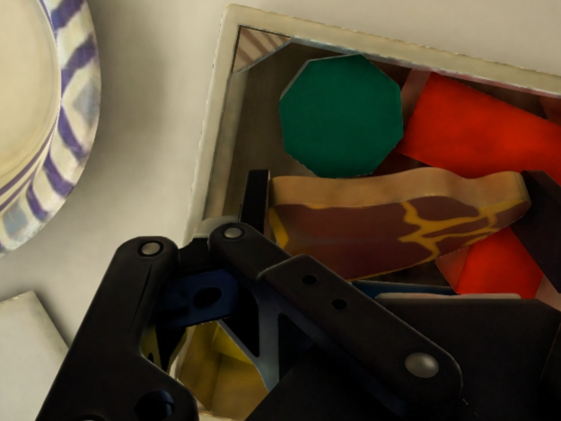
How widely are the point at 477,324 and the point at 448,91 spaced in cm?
9.1

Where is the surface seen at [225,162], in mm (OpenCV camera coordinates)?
(-19, -17, 176)

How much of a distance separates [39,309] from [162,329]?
13.0 cm

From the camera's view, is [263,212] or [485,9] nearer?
[263,212]

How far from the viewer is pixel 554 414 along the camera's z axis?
0.07 m

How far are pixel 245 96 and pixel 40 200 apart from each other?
0.08 metres

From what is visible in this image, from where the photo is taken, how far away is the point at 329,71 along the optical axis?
14.9 cm

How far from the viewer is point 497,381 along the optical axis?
0.267 ft

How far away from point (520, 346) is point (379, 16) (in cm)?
13.8

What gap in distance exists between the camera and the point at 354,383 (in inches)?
3.23

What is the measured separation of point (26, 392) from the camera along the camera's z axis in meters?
0.23

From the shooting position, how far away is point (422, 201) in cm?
14.7

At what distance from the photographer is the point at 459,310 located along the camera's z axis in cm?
9.7

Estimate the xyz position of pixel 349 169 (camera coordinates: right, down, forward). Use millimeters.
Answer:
(22, -13, 158)

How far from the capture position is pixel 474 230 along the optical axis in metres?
0.16

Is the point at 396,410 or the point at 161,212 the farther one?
the point at 161,212

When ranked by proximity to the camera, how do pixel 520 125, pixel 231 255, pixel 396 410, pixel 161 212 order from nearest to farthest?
pixel 396 410
pixel 231 255
pixel 520 125
pixel 161 212

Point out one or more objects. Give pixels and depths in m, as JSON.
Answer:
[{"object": "brown toy food slice", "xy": [403, 232], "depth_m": 0.163}, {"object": "green block", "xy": [341, 114], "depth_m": 0.152}]
